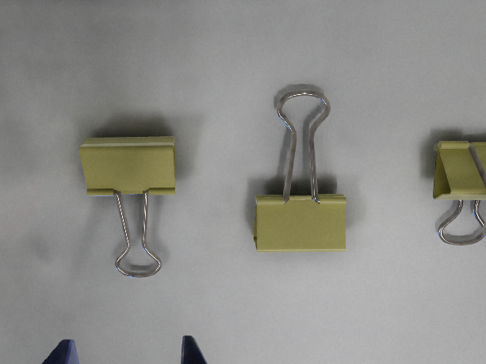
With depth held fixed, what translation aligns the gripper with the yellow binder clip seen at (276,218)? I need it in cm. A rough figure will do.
4 to the right, then 1 up
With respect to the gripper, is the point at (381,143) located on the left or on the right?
right
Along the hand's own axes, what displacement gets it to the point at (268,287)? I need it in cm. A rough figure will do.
4 to the right, then 2 down, then 5 forward
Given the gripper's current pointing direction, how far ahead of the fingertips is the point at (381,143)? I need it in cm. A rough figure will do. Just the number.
5
